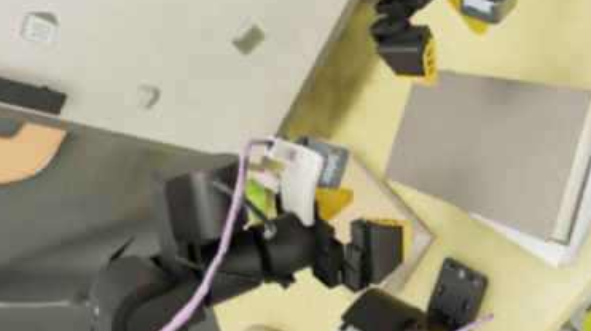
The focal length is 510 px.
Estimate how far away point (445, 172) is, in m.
0.651
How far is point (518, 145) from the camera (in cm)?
58.4
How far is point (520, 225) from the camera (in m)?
0.558
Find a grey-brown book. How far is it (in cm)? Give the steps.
Location: (488, 155)
Endpoints: (475, 214), (514, 79)
Size in pixels = sqrt((514 - 475)^2 + (214 - 79)^2) = 141 px
Physical size ≈ 16.6 cm
Distance from the camera = focal length * physical size / size in pixels = 510 * 16.6 / 141 = 60.0 cm
